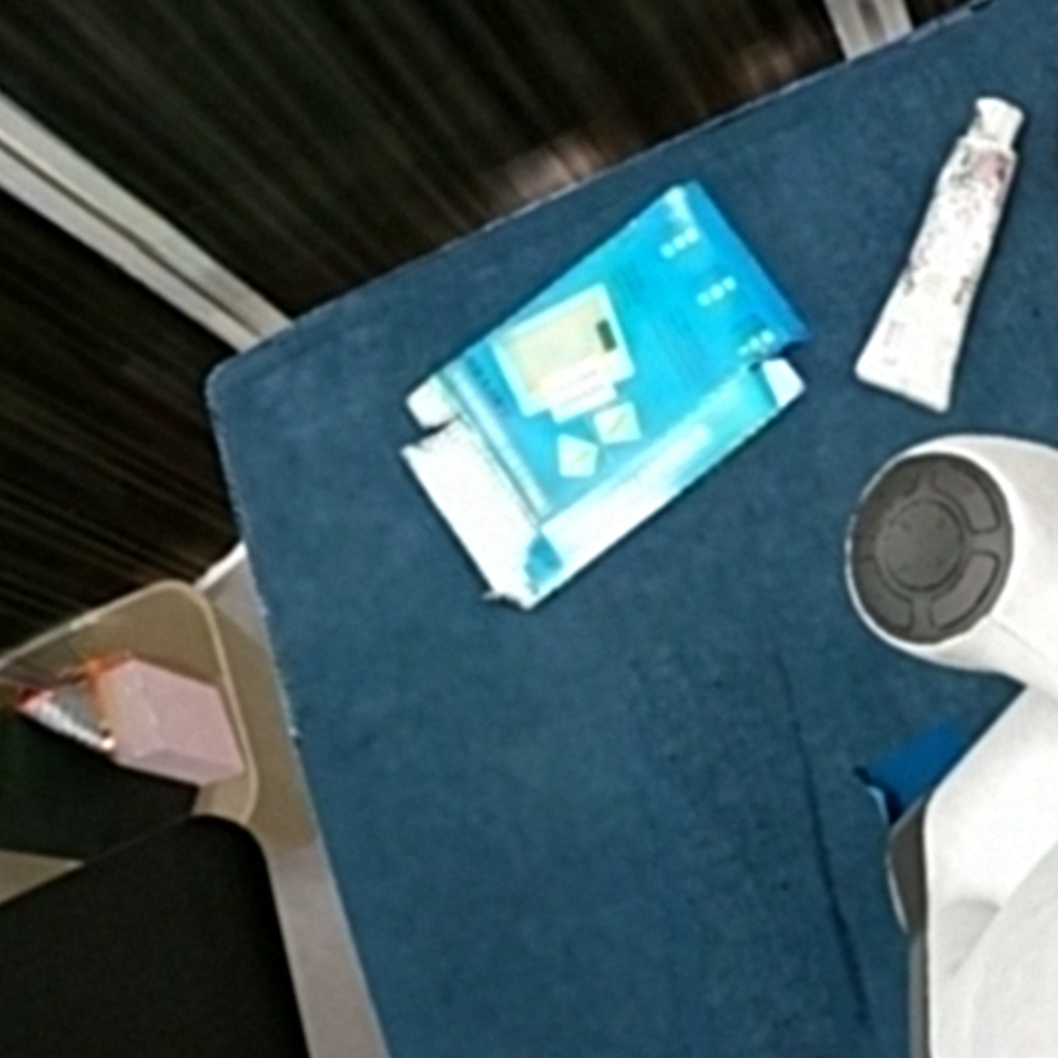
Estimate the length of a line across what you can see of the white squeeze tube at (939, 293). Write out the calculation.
Physical size ~ 15.9 cm
Edges: (899, 392), (1002, 142)
Size in pixels = sqrt((1002 - 899)**2 + (392 - 142)**2) = 270 px
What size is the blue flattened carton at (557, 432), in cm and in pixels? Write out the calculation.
Physical size ~ 23.9 cm
Edges: (445, 516), (765, 277)
Size in pixels = sqrt((765 - 445)**2 + (516 - 277)**2) = 399 px
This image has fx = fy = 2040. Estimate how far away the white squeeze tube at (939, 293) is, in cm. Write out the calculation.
Depth = focal length * physical size / size in pixels = 2040 * 15.9 / 270 = 120.1 cm
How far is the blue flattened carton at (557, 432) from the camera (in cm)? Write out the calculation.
Depth = focal length * physical size / size in pixels = 2040 * 23.9 / 399 = 122.2 cm
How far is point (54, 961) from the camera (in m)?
1.47
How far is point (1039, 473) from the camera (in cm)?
73.4
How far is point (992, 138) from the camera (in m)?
1.20
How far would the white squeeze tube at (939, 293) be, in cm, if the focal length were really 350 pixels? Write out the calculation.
Depth = focal length * physical size / size in pixels = 350 * 15.9 / 270 = 20.6 cm
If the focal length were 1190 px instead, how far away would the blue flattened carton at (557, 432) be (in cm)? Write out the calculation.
Depth = focal length * physical size / size in pixels = 1190 * 23.9 / 399 = 71.3 cm
